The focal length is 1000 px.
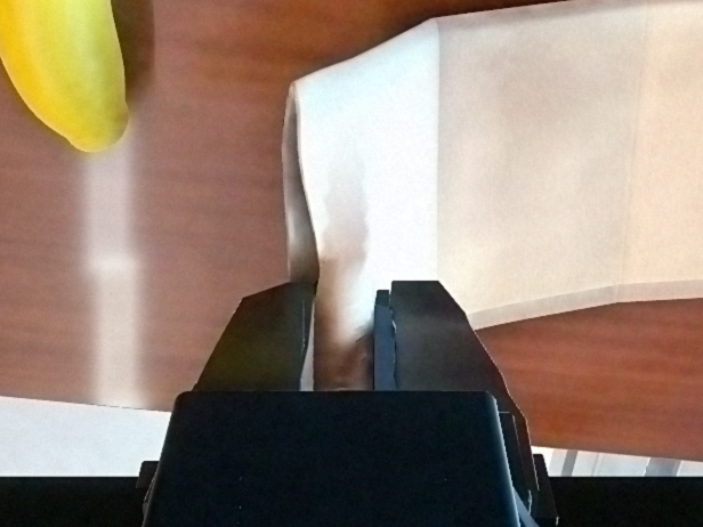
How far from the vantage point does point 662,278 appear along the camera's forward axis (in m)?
0.214

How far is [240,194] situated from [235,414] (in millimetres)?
133

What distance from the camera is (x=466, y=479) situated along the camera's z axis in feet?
0.246

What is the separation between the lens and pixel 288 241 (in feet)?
0.505

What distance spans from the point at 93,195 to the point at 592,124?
0.341ft

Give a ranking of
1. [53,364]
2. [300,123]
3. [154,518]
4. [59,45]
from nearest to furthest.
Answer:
[154,518]
[300,123]
[59,45]
[53,364]

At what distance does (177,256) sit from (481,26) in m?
0.083

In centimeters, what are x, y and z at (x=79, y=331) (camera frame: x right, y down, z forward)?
(-6.2, 1.5, 22.7)

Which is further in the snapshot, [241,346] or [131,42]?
[131,42]

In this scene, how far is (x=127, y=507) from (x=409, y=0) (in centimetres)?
11.2

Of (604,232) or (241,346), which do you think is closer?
(241,346)

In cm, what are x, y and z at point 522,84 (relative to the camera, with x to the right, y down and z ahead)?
(3.2, -3.3, 18.8)

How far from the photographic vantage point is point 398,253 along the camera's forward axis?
6.81 inches

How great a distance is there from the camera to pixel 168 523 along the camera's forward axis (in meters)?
0.071

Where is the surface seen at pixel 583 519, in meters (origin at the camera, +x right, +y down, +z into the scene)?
(0.028, 0.031, 0.120)

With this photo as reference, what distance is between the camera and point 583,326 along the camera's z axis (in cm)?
22.6

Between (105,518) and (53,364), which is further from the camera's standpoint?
(53,364)

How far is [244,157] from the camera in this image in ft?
0.681

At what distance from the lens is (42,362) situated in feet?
0.759

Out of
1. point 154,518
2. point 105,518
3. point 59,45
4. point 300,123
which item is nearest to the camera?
point 154,518

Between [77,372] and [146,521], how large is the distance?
168 millimetres

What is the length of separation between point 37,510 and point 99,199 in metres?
0.102

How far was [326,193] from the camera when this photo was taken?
154mm
